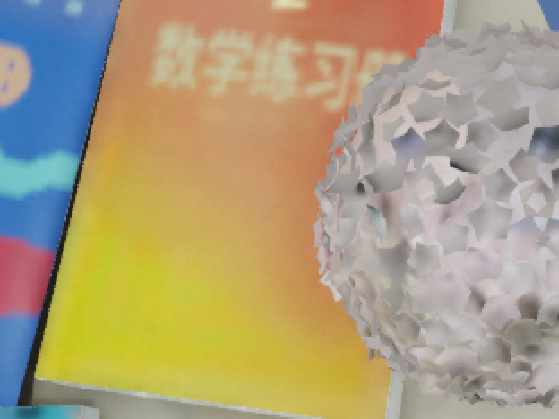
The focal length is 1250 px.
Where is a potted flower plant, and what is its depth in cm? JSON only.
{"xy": [541, 269], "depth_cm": 37.1}
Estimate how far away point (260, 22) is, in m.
0.567
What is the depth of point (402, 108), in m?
0.401
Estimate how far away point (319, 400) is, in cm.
50.3
